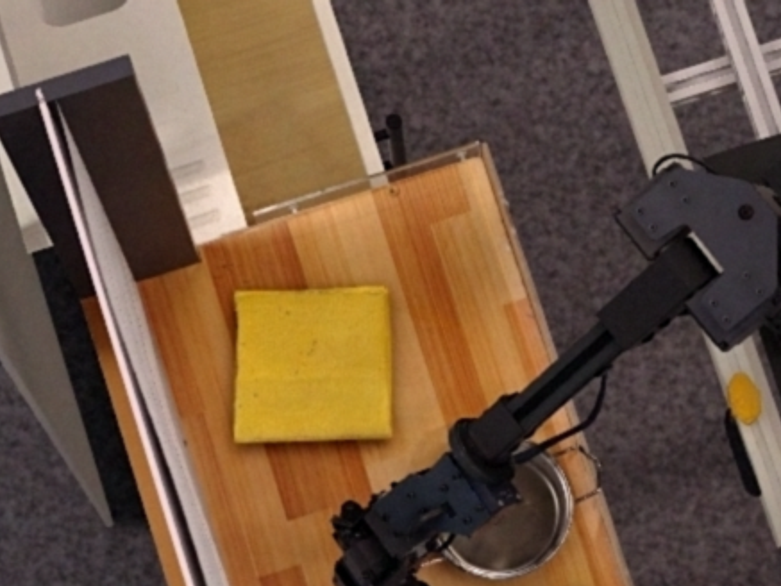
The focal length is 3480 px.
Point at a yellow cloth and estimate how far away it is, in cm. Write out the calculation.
Position in the image: (344, 392)
Edge pixels: (236, 365), (391, 363)
Apparent size = √((391 − 236)² + (365 − 363)²) = 155 px
Actual size ≈ 10.4 cm
Distance = focal length × actual size ÷ apparent size = 3480 × 10.4 ÷ 155 = 233.5 cm
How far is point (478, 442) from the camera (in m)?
2.053
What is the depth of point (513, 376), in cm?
233.0
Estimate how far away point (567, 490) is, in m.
2.286
